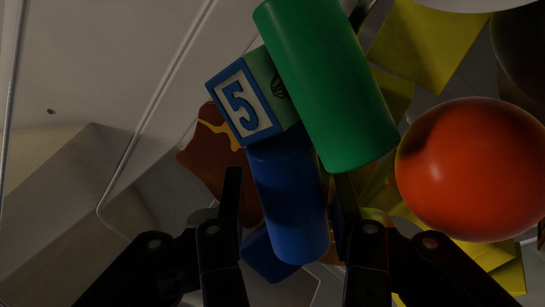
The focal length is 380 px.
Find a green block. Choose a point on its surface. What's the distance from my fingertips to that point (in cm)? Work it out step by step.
Where the fingertips would meet: pixel (285, 183), depth: about 17.4 cm
Green block: pixel (313, 71), depth: about 11.7 cm
Forward = object depth - fingertip depth = 11.7 - 17.4 = -5.7 cm
Right of the fingertips: about 0.7 cm
Down from the fingertips: about -3.9 cm
Total distance = sqrt(forward^2 + right^2 + down^2) = sqrt((-5.7)^2 + 0.7^2 + (-3.9)^2) = 6.9 cm
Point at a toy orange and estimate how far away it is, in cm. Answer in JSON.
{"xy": [485, 174], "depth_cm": 11.3}
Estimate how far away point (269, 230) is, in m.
0.174
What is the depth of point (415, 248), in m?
0.121
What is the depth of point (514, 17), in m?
0.092
